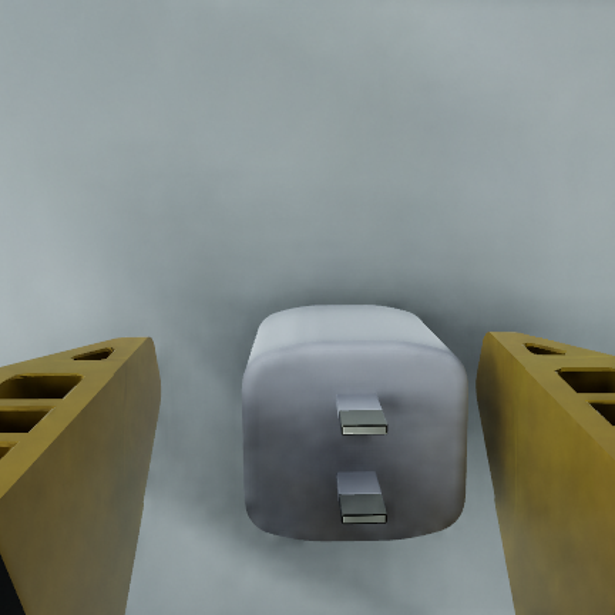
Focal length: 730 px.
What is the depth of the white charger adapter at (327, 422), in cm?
11.4
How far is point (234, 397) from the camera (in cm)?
15.8
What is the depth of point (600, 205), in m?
0.153
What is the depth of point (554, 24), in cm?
14.7
